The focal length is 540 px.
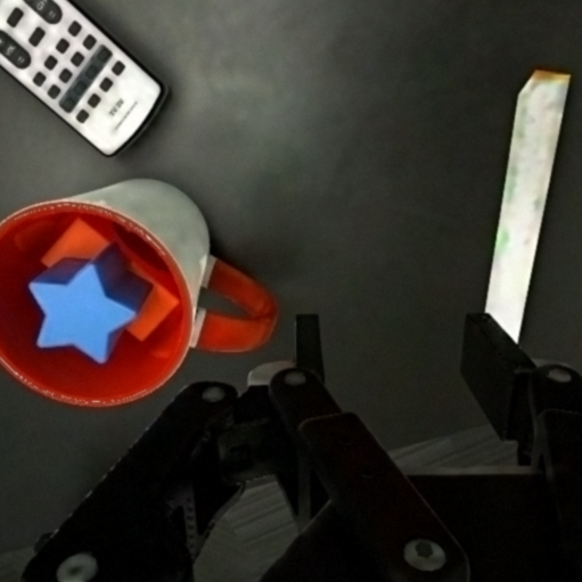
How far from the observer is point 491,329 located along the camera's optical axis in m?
0.15

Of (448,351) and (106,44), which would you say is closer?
(106,44)

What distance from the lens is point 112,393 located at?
239 millimetres

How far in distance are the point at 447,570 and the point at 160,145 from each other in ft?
0.92

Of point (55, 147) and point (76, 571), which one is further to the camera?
point (55, 147)

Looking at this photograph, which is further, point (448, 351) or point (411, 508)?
point (448, 351)

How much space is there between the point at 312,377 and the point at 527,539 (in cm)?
5.5

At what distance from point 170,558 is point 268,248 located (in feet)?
0.83

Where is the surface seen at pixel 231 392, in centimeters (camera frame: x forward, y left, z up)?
(12.0, 1.3, -2.2)

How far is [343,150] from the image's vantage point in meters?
0.31

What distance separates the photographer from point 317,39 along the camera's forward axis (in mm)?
286

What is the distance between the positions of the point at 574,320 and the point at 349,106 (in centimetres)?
19.5

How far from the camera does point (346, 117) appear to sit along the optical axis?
300 millimetres

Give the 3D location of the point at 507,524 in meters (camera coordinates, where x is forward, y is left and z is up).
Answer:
(0.086, -0.034, -0.037)

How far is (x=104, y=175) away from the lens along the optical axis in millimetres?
312

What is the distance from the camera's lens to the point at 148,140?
1.000ft

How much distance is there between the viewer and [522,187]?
12.16 inches
